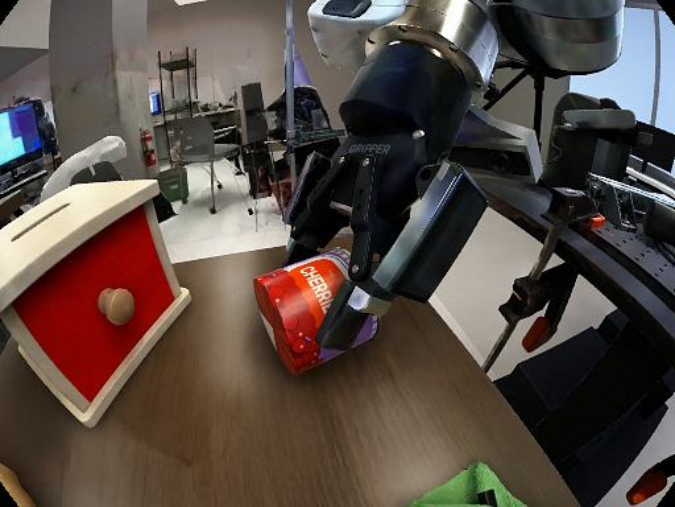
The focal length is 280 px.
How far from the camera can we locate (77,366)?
10.9cm

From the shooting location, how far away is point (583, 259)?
0.572ft

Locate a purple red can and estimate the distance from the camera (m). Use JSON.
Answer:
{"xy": [293, 310], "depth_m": 0.137}

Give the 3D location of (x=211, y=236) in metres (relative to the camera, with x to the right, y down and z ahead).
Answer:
(-0.872, -0.114, 1.808)

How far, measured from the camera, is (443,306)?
124.9 cm

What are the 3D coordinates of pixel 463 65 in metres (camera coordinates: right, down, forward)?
(0.073, -0.109, 0.126)

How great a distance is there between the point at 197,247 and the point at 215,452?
1792 mm

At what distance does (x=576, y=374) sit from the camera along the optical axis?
0.569 metres

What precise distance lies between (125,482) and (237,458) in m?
0.074

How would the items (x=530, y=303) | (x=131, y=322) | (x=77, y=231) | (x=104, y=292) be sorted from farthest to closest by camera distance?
(x=530, y=303), (x=131, y=322), (x=104, y=292), (x=77, y=231)

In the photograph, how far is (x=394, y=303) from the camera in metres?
0.228

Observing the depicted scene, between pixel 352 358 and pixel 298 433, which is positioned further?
pixel 352 358

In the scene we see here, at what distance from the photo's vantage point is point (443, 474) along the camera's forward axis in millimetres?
109

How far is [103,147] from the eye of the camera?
3.349 feet

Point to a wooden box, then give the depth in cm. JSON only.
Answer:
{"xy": [66, 250], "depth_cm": 9.9}

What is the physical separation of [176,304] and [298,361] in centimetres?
13.4

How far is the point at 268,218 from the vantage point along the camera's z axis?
2.059 metres

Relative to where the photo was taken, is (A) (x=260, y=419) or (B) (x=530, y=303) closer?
(A) (x=260, y=419)

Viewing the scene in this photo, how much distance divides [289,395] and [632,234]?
14.84 inches
